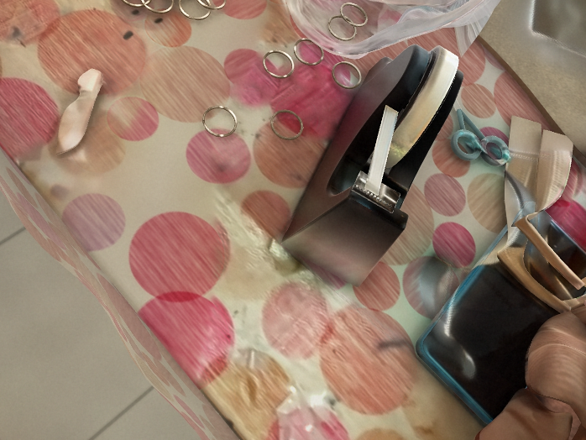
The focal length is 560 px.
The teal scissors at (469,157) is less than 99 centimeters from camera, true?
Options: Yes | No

Yes

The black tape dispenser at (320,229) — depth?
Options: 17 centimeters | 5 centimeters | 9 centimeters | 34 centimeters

34 centimeters

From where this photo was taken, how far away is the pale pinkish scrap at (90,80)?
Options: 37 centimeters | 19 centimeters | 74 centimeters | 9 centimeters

37 centimeters

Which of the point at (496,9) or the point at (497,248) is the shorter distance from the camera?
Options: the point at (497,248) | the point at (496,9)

the point at (497,248)

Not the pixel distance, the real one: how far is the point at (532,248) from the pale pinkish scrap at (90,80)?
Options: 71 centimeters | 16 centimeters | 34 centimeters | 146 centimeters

34 centimeters

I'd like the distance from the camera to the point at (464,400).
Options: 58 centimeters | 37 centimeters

37 centimeters

